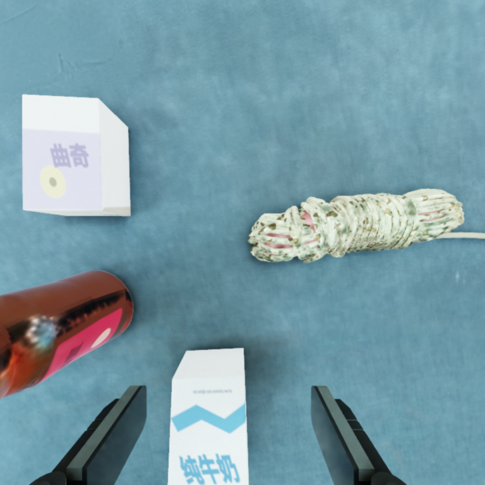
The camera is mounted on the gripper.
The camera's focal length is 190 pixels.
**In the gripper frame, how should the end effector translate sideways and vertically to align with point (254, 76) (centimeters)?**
Right by 1.9 centimeters, up by 24.1 centimeters.

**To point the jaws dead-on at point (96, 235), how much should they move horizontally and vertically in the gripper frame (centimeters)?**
Left by 13.5 centimeters, up by 8.8 centimeters.

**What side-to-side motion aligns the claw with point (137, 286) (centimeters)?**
Left by 9.5 centimeters.

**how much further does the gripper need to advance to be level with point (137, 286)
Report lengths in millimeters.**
82 millimeters.

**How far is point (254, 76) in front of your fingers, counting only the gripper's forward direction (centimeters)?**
8.2 centimeters.

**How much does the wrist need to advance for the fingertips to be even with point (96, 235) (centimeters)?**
8.2 centimeters.

